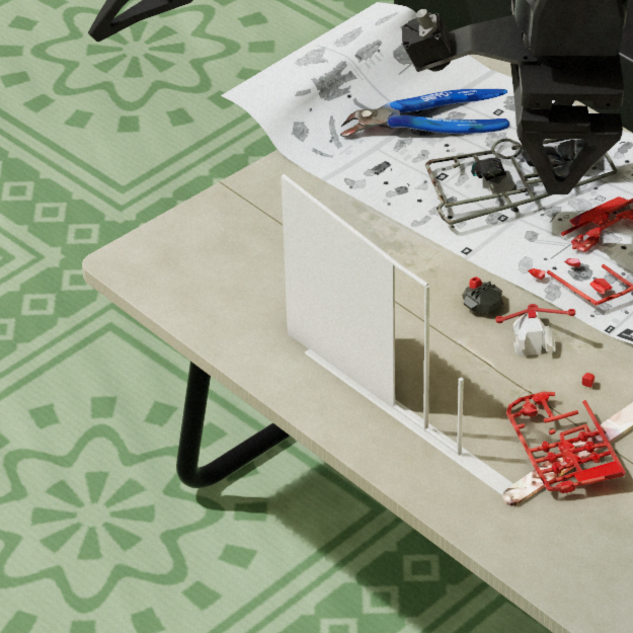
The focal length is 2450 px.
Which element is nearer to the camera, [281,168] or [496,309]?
[496,309]

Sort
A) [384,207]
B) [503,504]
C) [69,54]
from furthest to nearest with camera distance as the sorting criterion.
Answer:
[69,54], [384,207], [503,504]

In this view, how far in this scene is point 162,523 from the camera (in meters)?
1.790

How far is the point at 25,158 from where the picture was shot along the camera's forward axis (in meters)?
2.124

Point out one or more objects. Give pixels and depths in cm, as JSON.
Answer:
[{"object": "blue handled nippers", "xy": [385, 111], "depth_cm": 175.2}, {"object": "dark grey parts runner", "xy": [492, 171], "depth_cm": 169.1}, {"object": "white panel", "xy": [339, 289], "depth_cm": 152.1}, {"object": "red parts runner", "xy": [567, 456], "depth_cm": 149.1}]

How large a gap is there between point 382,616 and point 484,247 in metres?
0.272

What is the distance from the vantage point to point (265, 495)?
5.933 feet

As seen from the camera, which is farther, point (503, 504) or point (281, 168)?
point (281, 168)

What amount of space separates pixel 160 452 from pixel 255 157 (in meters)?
0.369

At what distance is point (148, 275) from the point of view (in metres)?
1.644

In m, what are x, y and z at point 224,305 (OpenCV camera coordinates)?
(-0.061, -0.007, 1.620)

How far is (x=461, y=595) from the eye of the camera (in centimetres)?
173.0

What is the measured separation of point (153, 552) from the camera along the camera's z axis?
1.768 m

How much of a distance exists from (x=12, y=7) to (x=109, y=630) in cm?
79.0

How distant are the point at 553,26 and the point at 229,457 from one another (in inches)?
18.27

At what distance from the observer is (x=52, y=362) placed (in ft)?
6.315

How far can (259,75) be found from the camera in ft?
5.820

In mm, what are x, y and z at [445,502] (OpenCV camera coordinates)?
(78, 112, 1477)
